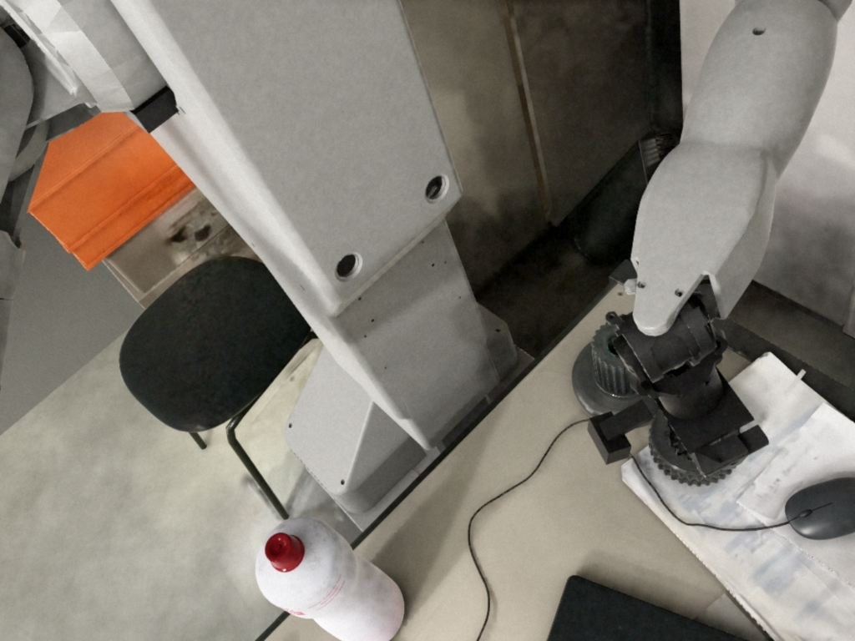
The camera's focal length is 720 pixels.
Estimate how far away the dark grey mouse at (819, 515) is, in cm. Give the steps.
Actual span ≈ 5.9 cm
Opposite edges: (819, 482), (819, 540)
Apparent span = 540 − 482 = 58 px
Distance = focal length × actual span ÷ apparent span = 720 × 5.9 ÷ 58 = 73.2 cm
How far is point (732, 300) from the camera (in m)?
0.602
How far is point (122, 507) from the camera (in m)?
1.890
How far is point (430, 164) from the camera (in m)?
0.691
